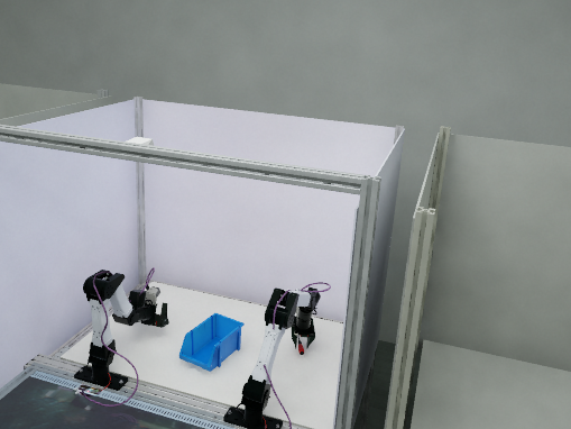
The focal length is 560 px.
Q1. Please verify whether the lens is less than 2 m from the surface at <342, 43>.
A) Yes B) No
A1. B

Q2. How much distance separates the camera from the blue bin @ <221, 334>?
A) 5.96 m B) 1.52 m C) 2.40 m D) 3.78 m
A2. C

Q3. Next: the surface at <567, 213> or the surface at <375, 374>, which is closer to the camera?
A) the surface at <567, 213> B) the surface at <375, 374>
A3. A

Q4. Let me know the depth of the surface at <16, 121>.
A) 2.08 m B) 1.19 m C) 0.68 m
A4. A

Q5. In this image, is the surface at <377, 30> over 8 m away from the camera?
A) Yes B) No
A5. B

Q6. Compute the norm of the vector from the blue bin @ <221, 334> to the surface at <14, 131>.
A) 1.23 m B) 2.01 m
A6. A

